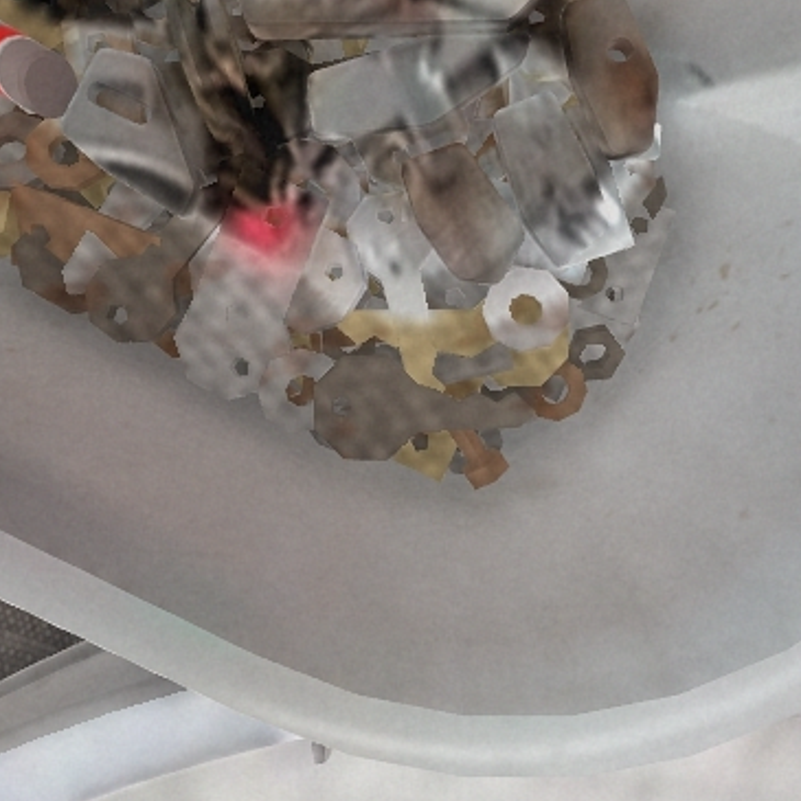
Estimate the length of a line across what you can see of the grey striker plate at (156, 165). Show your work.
Real size ~ 1.7 cm
Opposite edges: (116, 178), (168, 94)
Size in the image = sqrt((168 - 116)**2 + (178 - 94)**2) = 99 px
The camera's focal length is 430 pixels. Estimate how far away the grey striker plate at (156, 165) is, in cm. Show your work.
Distance from the camera = focal length * real size / size in the image = 430 * 1.7 / 99 = 7.4 cm
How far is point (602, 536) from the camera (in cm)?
6.7
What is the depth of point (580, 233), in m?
0.076
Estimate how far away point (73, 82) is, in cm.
7.4
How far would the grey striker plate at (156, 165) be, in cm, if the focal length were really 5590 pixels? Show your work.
Distance from the camera = focal length * real size / size in the image = 5590 * 1.7 / 99 = 96.0 cm
